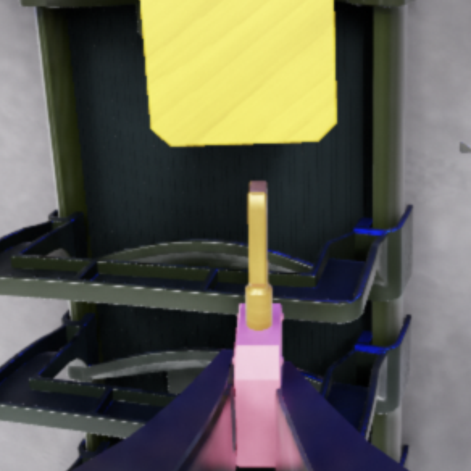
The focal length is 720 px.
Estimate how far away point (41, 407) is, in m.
0.183
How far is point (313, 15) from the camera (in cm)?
9.3
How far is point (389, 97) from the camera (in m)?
0.201
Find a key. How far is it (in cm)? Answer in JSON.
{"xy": [258, 331], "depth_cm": 12.9}
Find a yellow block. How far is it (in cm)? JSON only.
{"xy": [254, 28], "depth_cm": 9.4}
